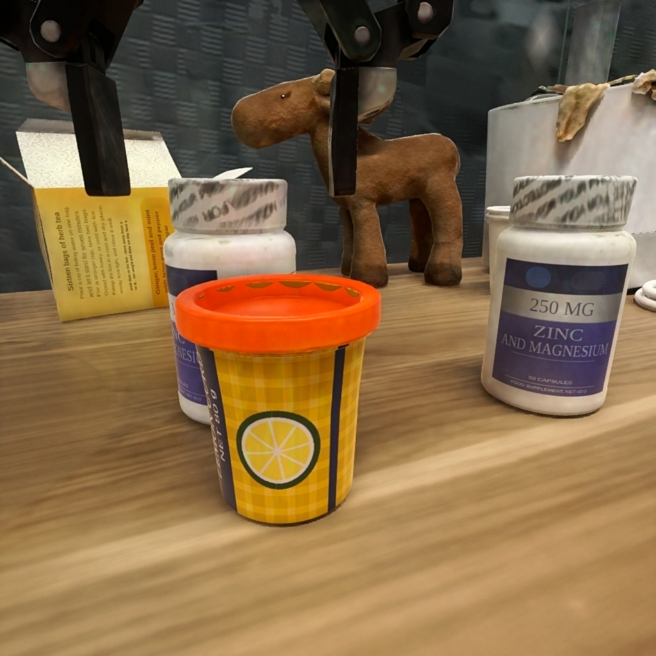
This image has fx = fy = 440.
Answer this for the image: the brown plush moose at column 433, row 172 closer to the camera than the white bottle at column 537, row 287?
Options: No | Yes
No
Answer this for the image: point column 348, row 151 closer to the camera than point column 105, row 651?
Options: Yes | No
No
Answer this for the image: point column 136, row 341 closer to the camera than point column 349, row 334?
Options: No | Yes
No
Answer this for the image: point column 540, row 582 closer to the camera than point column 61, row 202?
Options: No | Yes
Yes
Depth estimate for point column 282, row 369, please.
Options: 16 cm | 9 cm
9 cm
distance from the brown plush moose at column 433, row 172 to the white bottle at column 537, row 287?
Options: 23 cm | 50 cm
23 cm
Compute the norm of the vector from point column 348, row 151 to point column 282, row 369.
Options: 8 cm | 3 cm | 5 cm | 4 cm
8 cm
